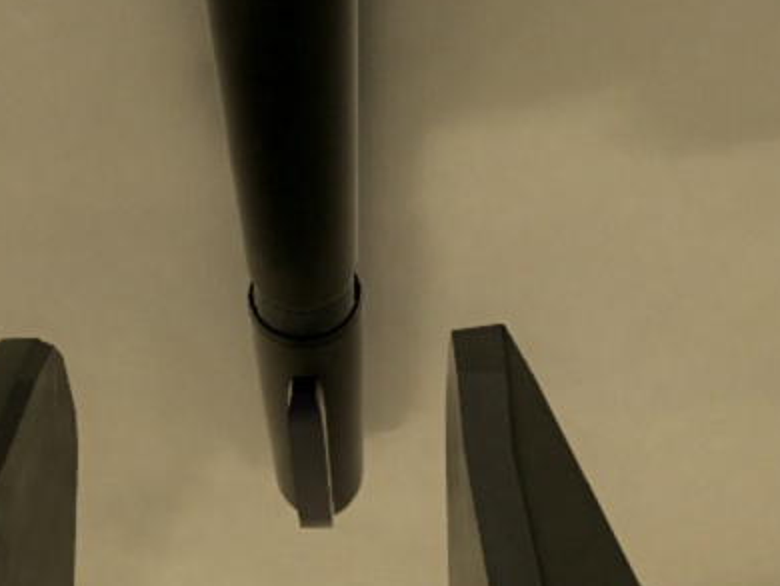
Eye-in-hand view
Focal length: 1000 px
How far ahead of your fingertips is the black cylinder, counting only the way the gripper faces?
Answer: 14 millimeters
